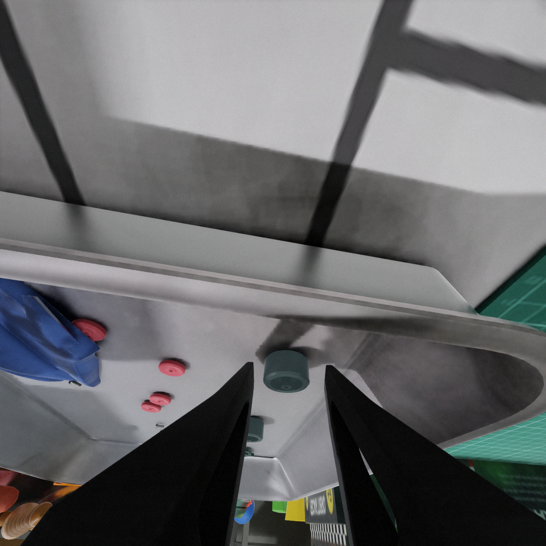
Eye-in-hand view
How far ahead of your fingertips is the spot at (531, 454), counting only the way the gripper faces? 63 mm
How far ahead of your fingertips is the spot at (250, 453), counting only the way the gripper faces? 74 mm
How far ahead of your fingertips is the spot at (237, 507), counting only the way the gripper faces? 88 mm
Q: Based on the wrist camera image, which vertical direction must the end effector shift to point directly at the spot at (237, 507)? down
Is the spot at (531, 454) left or right of the gripper, and by how much? right by 218 mm
Need the left-right offset of the spot at (237, 507) wrt the fingertips. left by 58 mm
